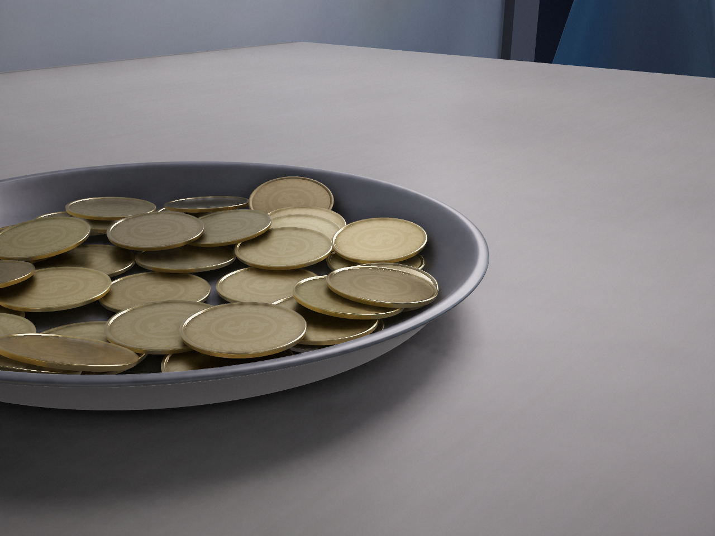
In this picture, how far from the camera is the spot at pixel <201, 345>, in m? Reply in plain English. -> Maybe 0.216 meters.
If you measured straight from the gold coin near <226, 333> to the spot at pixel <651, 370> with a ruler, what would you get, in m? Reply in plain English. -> Roughly 0.113 meters in a straight line.
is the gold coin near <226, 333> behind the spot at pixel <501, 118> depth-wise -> No
